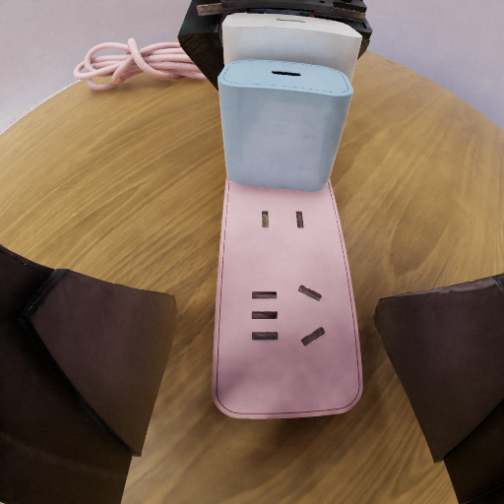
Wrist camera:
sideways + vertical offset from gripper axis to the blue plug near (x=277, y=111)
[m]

The move is 0.004m left and 0.059m up.

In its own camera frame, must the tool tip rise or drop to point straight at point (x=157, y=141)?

Needs to go up.

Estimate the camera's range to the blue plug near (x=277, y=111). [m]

About 0.070m from the camera.

